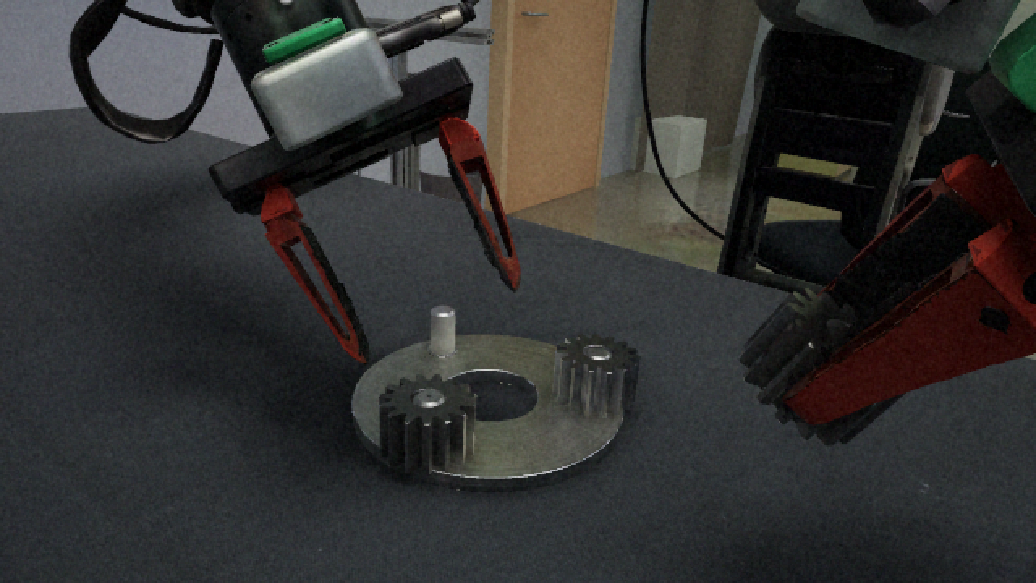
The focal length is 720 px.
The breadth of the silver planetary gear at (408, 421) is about 4.1 cm.
